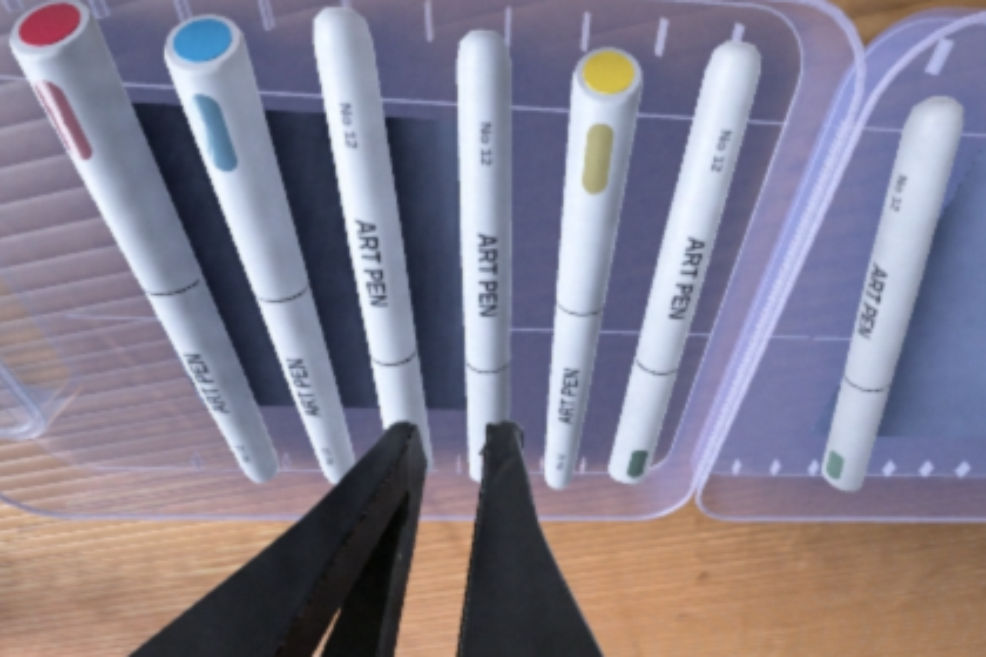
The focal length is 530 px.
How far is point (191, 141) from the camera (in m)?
0.109
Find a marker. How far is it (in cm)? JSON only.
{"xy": [346, 83], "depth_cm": 9.2}
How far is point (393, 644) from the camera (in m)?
0.095
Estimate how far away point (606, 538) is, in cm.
22.3
